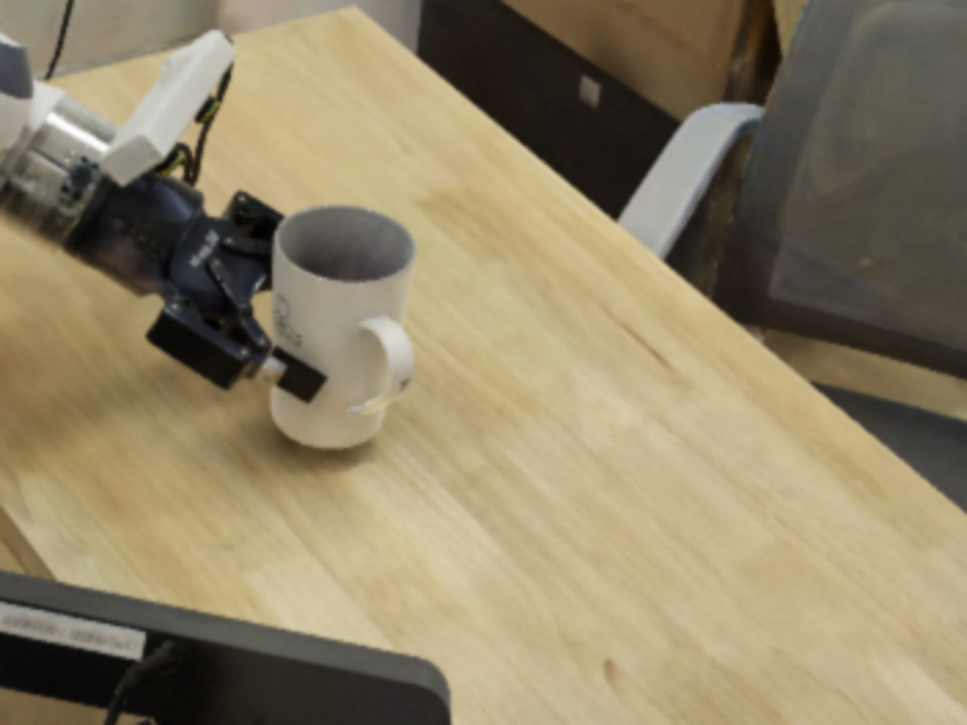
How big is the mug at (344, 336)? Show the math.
Actual size ≈ 14.6 cm
Opposite edges: (344, 203), (344, 446)
Size in the image = 446 - 203 = 243 px
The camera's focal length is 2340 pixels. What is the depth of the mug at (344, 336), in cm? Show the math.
Depth = focal length × actual size / size in the image = 2340 × 14.6 / 243 = 140.6 cm
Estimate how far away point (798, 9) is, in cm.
242.8
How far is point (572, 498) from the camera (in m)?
1.417
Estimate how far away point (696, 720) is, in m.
1.277
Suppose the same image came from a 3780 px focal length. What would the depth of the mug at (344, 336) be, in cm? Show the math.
Depth = focal length × actual size / size in the image = 3780 × 14.6 / 243 = 227.1 cm
